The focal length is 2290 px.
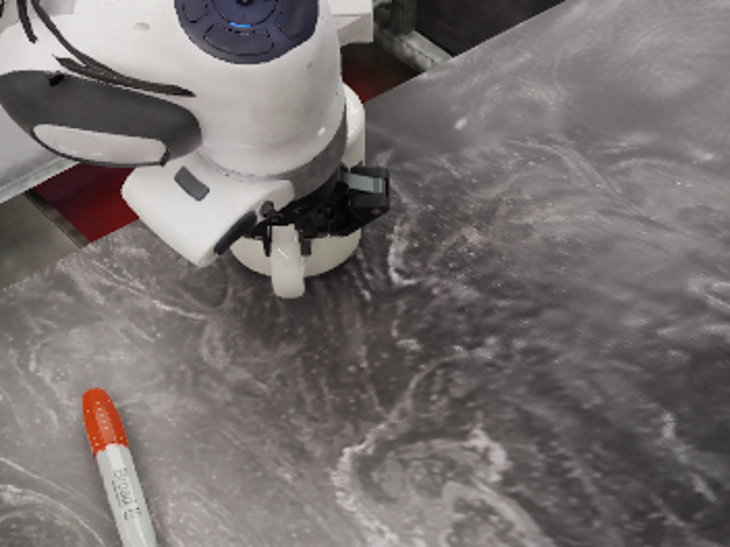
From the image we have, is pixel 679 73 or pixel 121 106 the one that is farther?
pixel 679 73

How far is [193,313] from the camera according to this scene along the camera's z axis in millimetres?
1477

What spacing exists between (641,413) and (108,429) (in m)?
0.322

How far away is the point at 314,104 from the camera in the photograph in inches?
46.04

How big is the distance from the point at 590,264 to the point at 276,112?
40.0cm

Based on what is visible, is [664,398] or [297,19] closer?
[297,19]

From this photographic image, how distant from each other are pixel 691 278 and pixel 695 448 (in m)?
0.150

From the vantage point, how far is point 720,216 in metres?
1.527

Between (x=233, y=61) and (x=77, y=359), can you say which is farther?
(x=77, y=359)

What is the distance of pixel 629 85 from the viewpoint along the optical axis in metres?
1.635

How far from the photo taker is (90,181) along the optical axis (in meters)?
3.097

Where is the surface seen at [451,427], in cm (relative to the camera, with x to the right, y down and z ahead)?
(5.2, 9.3, 139.3)

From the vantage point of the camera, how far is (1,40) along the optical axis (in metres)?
1.178

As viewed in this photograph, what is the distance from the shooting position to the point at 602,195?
154.7 cm

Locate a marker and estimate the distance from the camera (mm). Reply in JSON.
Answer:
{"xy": [139, 531], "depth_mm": 1322}

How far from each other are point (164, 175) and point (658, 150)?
17.93 inches

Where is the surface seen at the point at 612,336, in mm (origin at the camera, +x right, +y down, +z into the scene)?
(155, 40, 1446)

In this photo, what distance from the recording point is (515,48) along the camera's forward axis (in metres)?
1.673
